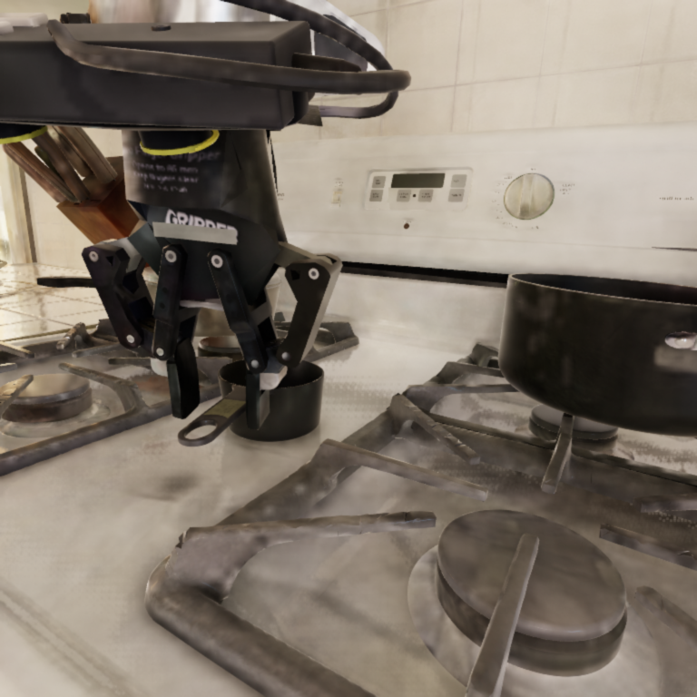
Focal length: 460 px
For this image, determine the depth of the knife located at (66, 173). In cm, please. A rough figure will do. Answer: 64cm.
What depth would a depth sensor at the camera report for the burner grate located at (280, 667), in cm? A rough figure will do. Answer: 15cm.
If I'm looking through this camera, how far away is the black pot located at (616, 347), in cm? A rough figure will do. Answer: 28cm.
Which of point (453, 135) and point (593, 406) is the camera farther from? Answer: Point (453, 135).
